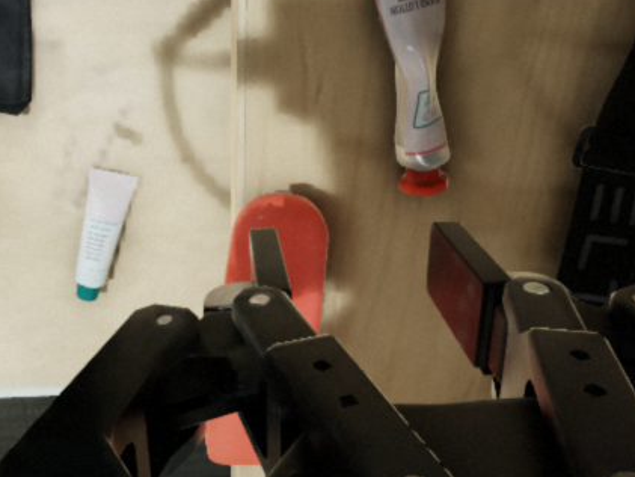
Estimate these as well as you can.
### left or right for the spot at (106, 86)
Left.

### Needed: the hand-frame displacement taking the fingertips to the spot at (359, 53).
Right: 1.3 centimeters, up: 4.7 centimeters, forward: 6.7 centimeters.

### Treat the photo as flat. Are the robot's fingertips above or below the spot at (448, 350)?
Above.

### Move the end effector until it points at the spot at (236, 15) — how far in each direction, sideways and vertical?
Left: 3.0 centimeters, up: 5.9 centimeters.

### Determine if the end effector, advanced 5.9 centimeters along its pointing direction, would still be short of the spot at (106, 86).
Yes.

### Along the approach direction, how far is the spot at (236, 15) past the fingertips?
6.8 centimeters.

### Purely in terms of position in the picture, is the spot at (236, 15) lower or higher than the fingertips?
Higher.

